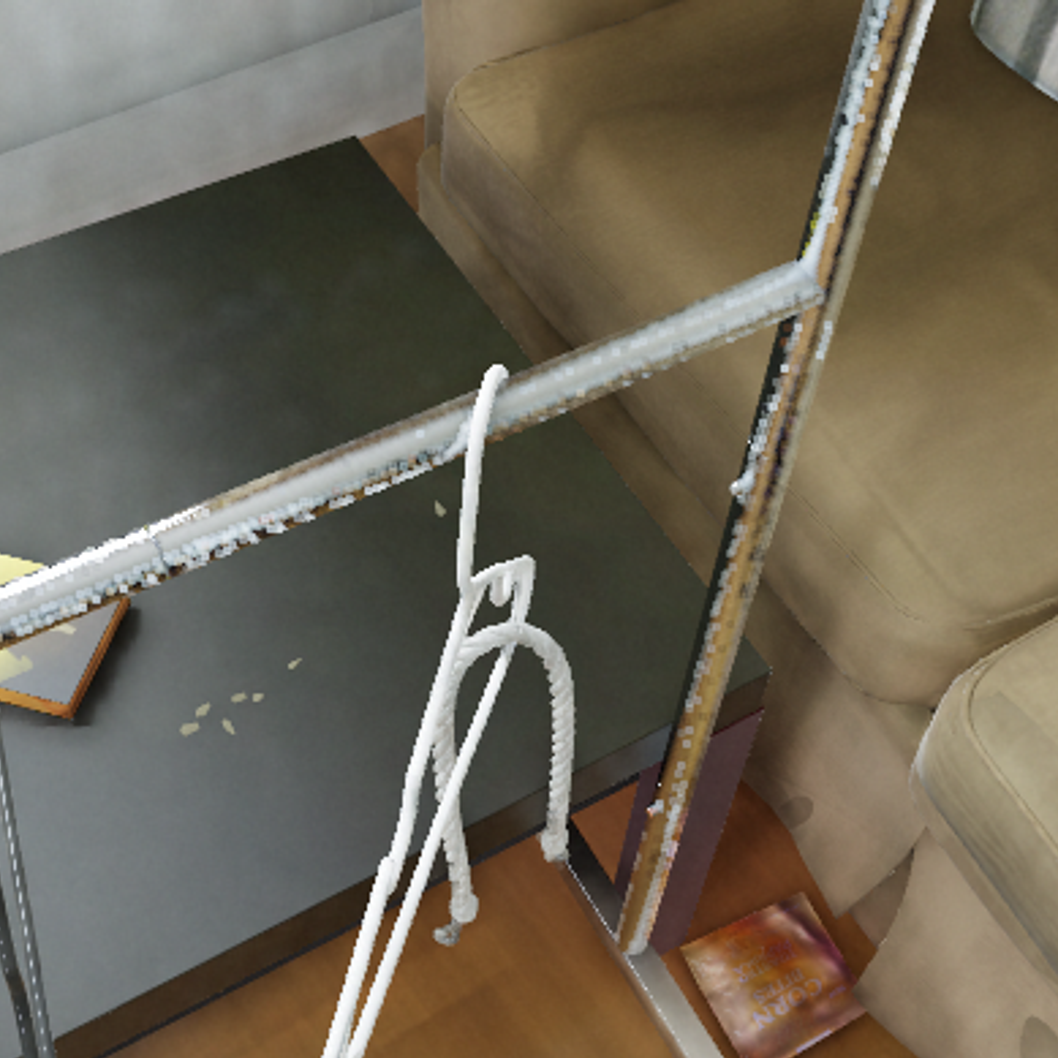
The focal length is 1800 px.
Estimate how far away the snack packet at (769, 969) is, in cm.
150.2
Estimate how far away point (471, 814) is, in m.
1.08
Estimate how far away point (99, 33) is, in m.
1.72
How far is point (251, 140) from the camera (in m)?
1.94
